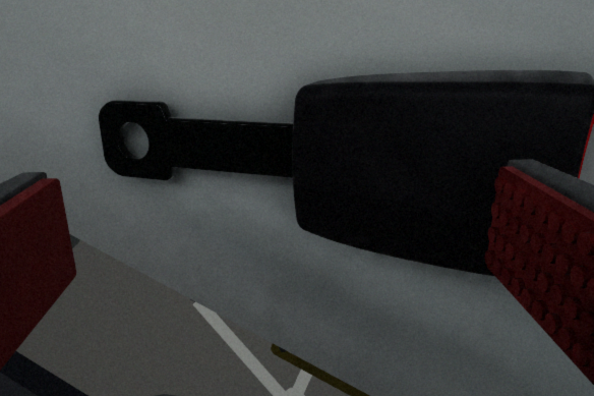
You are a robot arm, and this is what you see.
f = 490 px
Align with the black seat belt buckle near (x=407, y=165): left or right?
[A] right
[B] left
A
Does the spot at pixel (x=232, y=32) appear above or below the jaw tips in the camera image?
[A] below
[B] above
B
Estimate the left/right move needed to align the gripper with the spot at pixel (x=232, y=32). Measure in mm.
Left: 14 mm.
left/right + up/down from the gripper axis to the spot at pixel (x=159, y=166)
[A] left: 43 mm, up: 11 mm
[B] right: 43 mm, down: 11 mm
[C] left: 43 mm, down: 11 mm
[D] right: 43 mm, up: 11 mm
C
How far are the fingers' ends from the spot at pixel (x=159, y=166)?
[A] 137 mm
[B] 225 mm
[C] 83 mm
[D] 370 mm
C
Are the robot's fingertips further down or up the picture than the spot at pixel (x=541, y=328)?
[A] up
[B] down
A
